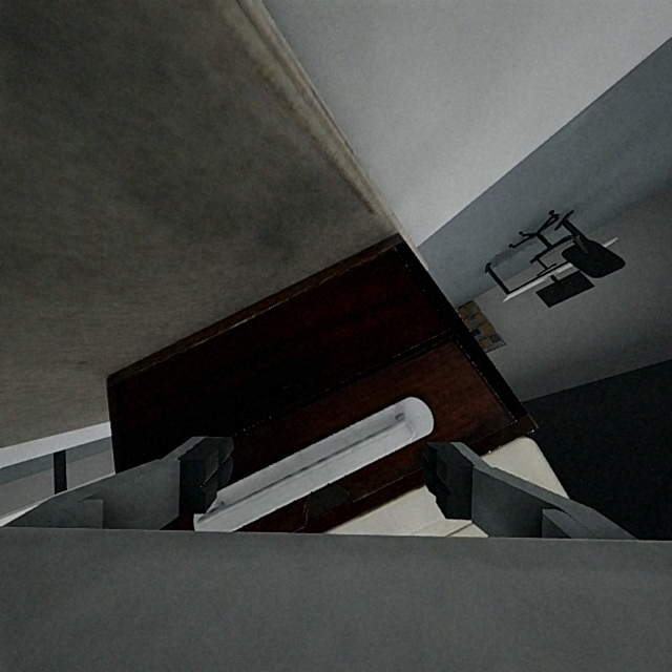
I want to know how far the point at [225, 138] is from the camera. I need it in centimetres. 9.0 cm.
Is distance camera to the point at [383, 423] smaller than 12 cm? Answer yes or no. No.
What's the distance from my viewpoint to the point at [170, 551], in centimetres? 2.9 cm.
